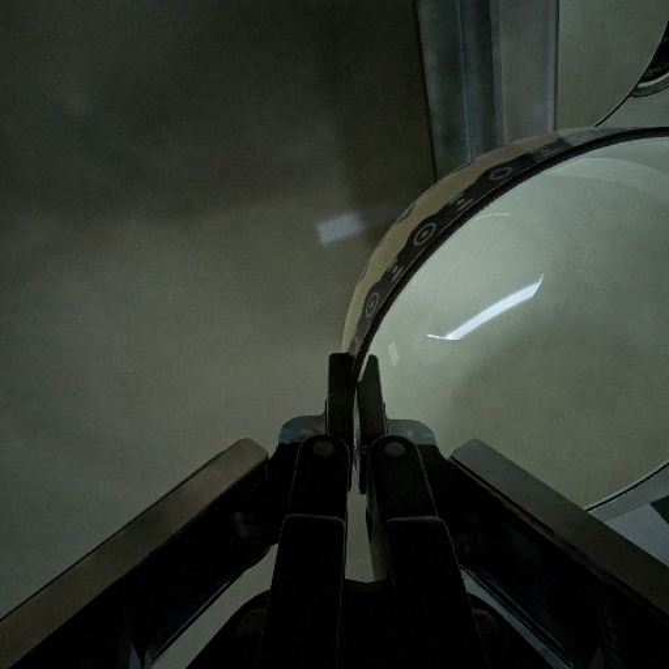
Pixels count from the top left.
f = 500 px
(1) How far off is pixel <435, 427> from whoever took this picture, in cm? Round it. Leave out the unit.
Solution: 22
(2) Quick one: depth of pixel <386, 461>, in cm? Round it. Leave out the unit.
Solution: 11
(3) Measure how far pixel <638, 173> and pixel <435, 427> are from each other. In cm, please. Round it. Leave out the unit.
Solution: 12
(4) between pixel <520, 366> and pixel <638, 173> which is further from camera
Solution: pixel <520, 366>
